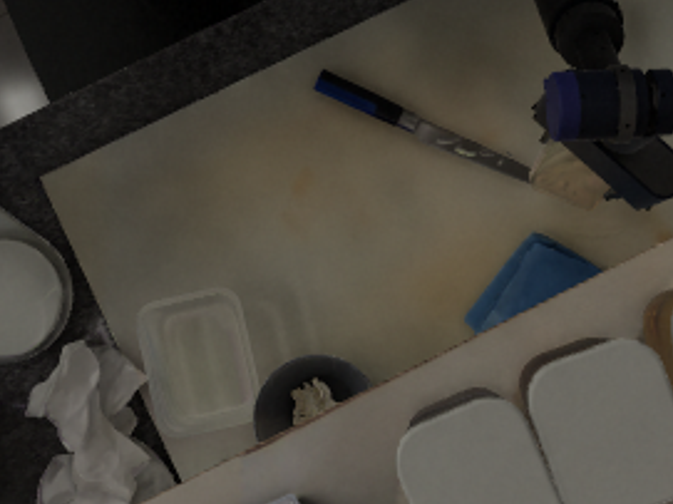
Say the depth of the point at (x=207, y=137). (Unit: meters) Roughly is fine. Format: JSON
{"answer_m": 1.6}
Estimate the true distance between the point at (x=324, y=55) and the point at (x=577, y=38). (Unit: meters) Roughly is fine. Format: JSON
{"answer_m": 0.4}
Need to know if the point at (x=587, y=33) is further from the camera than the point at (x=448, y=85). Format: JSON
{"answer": false}
